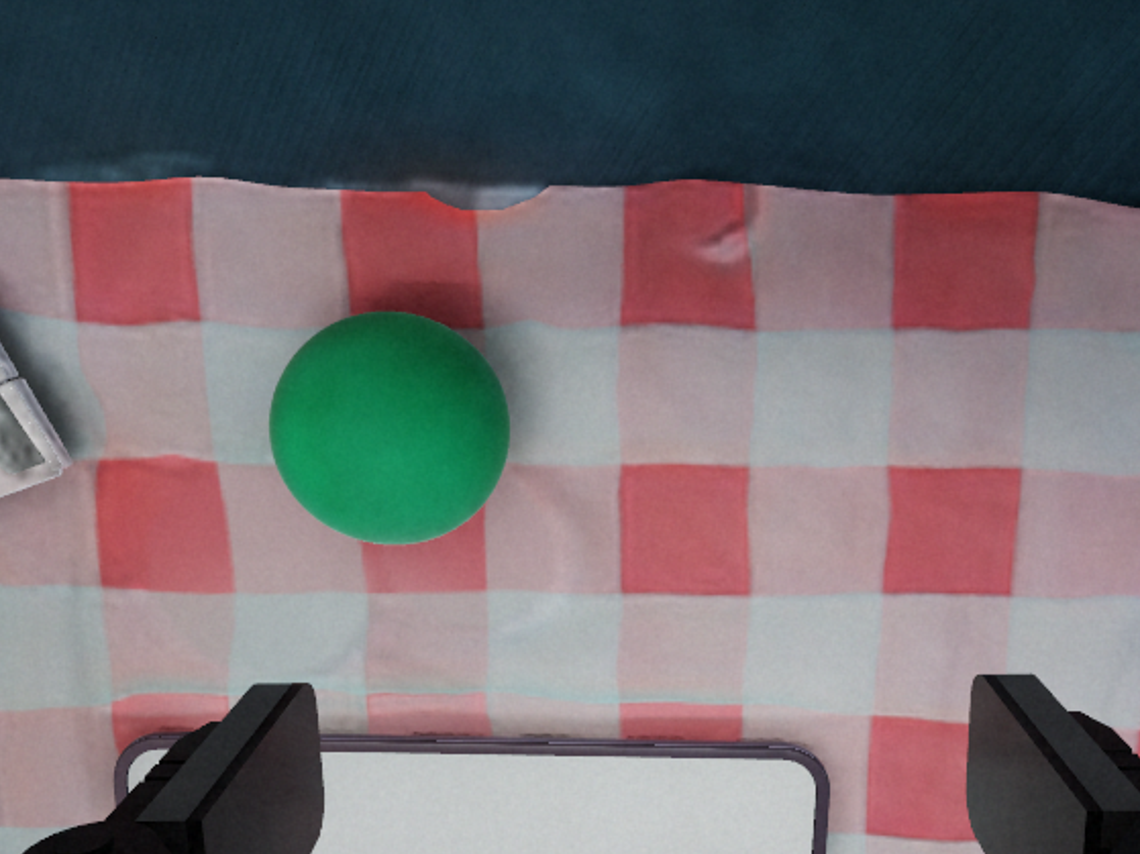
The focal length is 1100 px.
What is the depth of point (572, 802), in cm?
35.1
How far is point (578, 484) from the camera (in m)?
0.334
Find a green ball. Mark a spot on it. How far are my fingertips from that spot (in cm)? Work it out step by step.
Where the fingertips would meet: pixel (642, 725), depth ≈ 15.1 cm
Green ball: pixel (361, 439), depth ≈ 27.1 cm
Forward = object depth - fingertip depth = 27.1 - 15.1 = 12.0 cm
Right of the fingertips ≈ -6.7 cm
Down from the fingertips ≈ -4.3 cm
Total distance = √(forward² + right² + down²) = √(12.0² + (-6.7)² + (-4.3)²) = 14.4 cm
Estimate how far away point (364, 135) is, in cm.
31.5
